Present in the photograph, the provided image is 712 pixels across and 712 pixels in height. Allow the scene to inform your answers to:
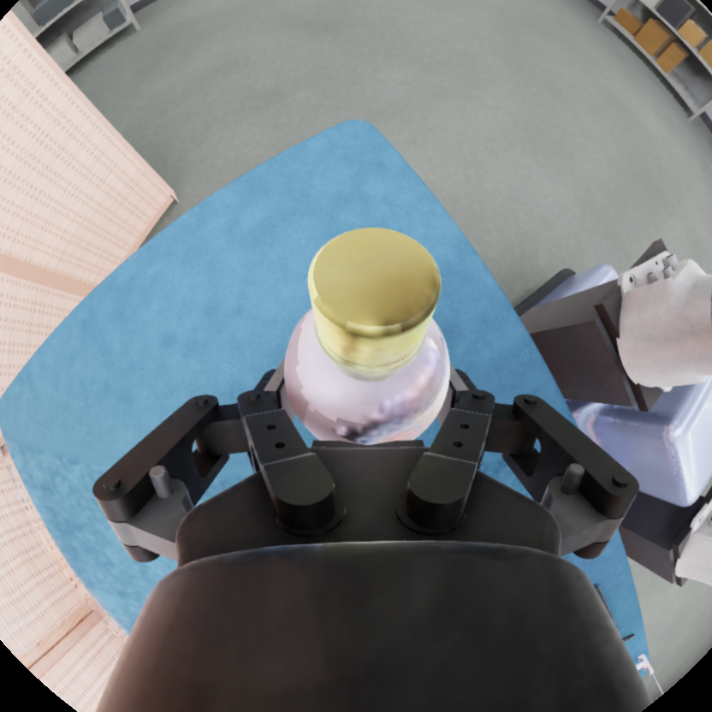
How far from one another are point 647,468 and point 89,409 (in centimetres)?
85.6

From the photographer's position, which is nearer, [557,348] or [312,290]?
[312,290]

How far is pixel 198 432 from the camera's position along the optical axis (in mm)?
93

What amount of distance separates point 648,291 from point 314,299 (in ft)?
1.349

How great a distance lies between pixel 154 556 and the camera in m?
0.065

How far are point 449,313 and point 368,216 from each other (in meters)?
0.135

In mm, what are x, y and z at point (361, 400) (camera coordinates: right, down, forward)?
(2, 13, 97)

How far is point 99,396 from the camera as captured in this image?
31.5 centimetres

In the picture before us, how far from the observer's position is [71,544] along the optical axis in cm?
30.6

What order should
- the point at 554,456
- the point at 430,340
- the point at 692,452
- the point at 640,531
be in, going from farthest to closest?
the point at 640,531, the point at 692,452, the point at 430,340, the point at 554,456

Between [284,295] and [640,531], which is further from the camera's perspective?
[640,531]

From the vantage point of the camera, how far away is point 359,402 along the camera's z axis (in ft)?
0.317

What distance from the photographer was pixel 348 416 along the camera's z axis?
98 millimetres

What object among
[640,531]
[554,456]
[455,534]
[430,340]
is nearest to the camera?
[455,534]

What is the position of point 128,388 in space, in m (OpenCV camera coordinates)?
(-0.264, 0.043, 0.316)

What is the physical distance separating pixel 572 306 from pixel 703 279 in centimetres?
25.3

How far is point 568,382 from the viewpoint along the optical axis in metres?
0.463

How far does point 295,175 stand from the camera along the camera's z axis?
327 millimetres

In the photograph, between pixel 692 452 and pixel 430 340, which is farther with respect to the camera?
pixel 692 452

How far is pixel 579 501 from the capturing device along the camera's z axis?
65mm

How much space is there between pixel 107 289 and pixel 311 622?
17.28 inches

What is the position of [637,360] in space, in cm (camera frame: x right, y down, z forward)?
(34.2, 1.4, 29.4)

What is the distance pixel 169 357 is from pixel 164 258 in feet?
0.374
